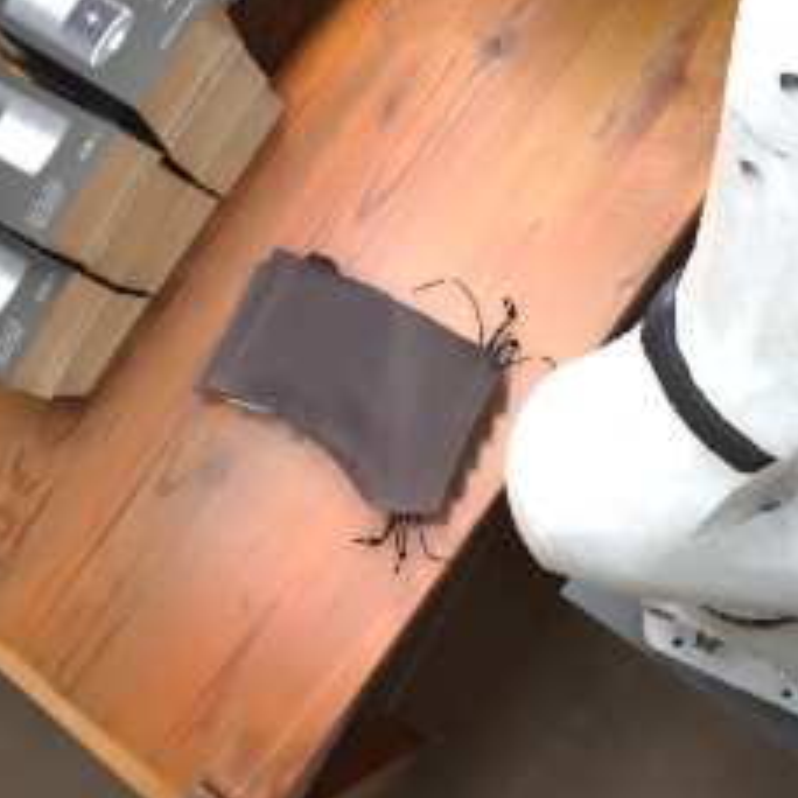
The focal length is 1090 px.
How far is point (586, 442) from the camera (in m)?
0.437
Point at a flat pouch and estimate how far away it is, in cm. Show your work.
Pixel: (267, 274)
Opposite edges: (201, 391), (271, 262)
Apparent span = √((271 − 201)² + (391 − 262)²) = 147 px
Real span ≈ 12.0 cm
Depth = focal length × real span / apparent span = 1090 × 12.0 / 147 = 89.0 cm
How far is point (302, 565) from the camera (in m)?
0.861
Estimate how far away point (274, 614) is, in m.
0.859
